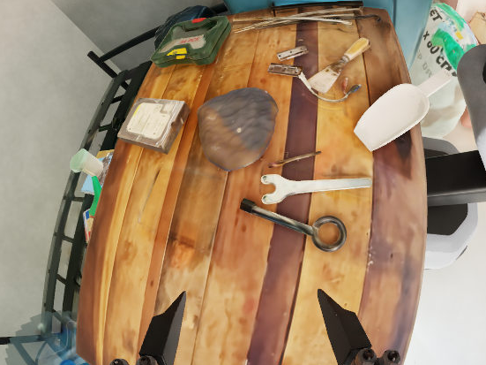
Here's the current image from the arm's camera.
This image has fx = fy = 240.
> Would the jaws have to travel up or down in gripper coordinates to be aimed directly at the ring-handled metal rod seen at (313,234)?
down
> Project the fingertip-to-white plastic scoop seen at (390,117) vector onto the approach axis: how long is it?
0.223 meters
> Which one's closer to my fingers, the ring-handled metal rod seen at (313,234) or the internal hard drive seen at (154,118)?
the ring-handled metal rod
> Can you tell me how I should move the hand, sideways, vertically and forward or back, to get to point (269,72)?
0.051 meters right; 0.204 meters up; 0.349 meters forward
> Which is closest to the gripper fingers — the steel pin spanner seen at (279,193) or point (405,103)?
the steel pin spanner seen at (279,193)
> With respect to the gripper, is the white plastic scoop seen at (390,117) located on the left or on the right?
right
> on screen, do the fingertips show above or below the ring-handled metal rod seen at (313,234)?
below
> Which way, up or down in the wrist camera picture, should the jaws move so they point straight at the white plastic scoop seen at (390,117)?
up
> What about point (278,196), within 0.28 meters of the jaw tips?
yep
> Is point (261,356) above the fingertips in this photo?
nope
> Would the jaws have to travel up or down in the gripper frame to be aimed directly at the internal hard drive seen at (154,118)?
up
